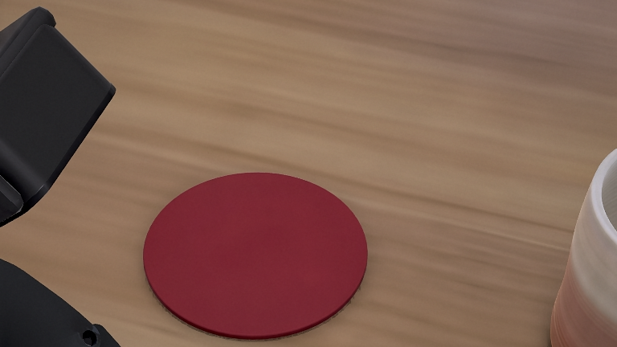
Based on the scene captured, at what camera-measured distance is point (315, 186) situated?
2.297 ft

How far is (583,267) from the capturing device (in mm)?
591

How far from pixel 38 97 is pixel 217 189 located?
1.137 feet

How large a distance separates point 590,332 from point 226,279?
14.8 cm

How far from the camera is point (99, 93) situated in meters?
0.365

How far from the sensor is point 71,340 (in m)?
0.453

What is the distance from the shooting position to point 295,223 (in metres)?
0.685

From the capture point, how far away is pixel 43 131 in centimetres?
35.1

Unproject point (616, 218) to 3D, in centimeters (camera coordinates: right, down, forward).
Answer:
(11.6, 1.7, 63.4)

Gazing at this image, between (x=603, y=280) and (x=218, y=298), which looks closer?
(x=603, y=280)

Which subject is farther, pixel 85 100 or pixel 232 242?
pixel 232 242

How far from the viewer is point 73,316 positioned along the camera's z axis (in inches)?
17.97

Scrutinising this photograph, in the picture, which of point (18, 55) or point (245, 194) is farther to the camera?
point (245, 194)

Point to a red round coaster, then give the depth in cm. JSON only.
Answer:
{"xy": [296, 246], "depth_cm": 67.6}

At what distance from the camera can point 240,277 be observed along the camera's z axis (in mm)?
663

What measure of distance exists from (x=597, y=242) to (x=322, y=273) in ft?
0.420

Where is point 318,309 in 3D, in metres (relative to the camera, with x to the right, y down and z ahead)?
(0.004, 0.053, 0.651)

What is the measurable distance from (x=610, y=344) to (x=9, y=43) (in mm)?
304
